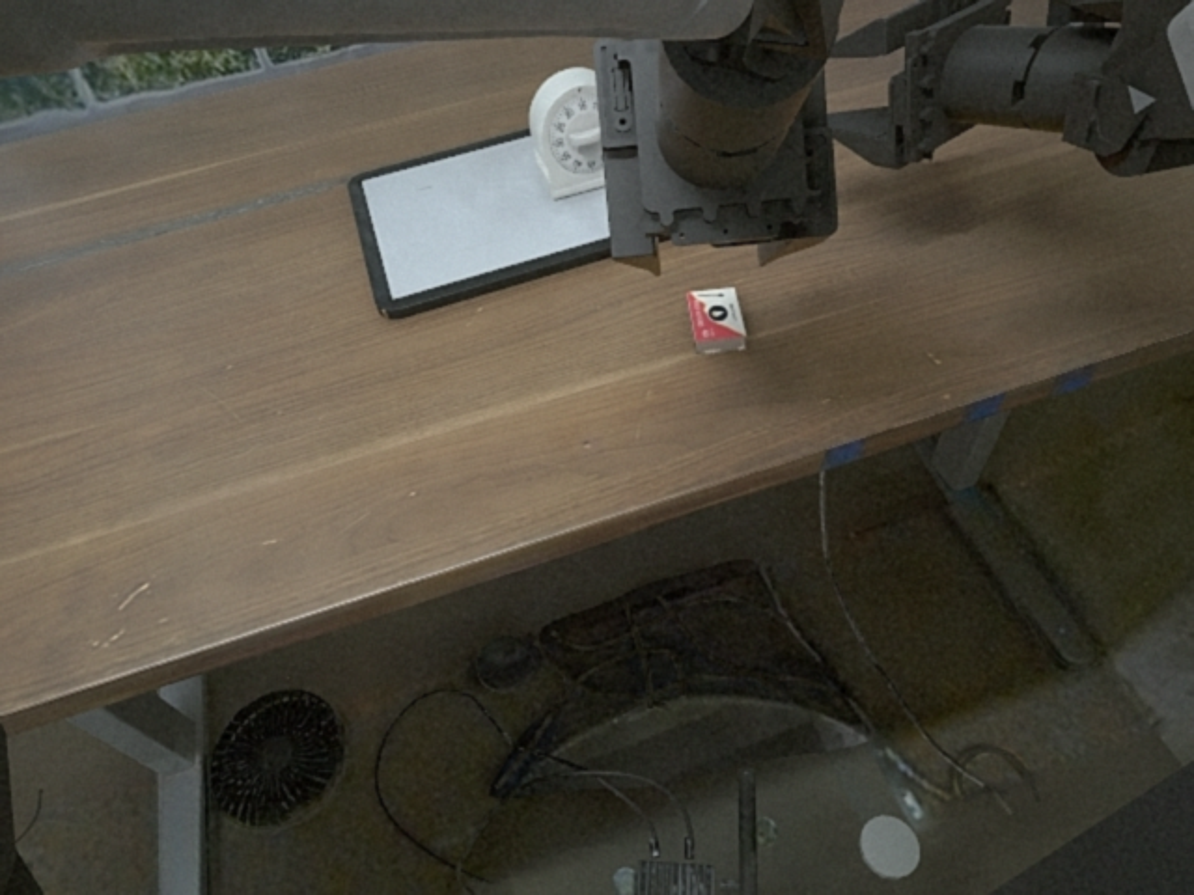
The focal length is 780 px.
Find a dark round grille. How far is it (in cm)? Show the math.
Location: (297, 765)
Endpoints: (277, 689), (277, 831)
Size in pixels = 831 - 689 = 142 px
Actual size ≈ 21.2 cm
Distance = focal length × actual size / size in pixels = 780 × 21.2 / 142 = 116.5 cm
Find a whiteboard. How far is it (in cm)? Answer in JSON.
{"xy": [467, 224], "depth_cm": 66.7}
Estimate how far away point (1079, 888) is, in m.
0.493
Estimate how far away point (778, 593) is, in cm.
138.1
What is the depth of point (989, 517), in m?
1.400
